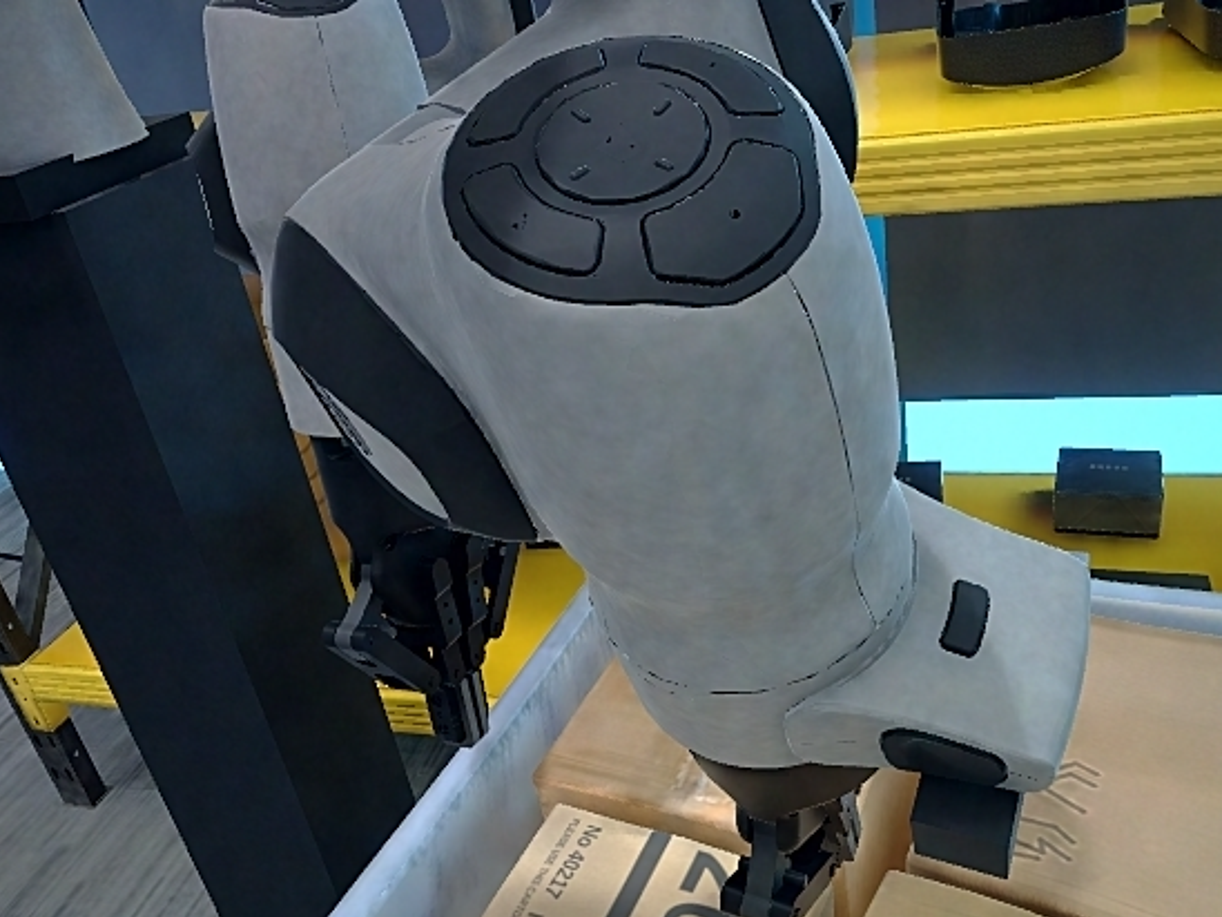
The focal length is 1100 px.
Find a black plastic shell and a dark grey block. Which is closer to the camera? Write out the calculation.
Black plastic shell: at (1075, 34), depth ≈ 78.3 cm
Dark grey block: at (1087, 500), depth ≈ 122.0 cm
Comparison: 78.3 < 122.0
Answer: black plastic shell
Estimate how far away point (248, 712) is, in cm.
84.9
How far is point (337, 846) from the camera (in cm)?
94.2
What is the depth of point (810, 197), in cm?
19.2
